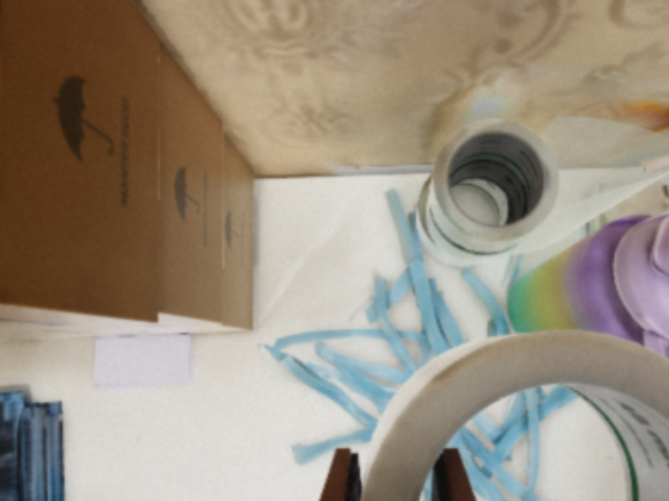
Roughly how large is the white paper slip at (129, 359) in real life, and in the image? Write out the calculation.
Actual size ~ 10.8 cm
Opposite edges: (95, 359), (190, 359)
Size in the image = 190 - 95 = 95 px
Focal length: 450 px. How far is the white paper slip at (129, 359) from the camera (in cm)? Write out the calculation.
Depth = focal length * actual size / size in the image = 450 * 10.8 / 95 = 51.2 cm
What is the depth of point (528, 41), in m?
0.319
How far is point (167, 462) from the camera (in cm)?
49.9
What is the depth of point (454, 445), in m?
0.481
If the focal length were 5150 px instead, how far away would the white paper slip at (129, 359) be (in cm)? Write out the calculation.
Depth = focal length * actual size / size in the image = 5150 * 10.8 / 95 = 585.5 cm
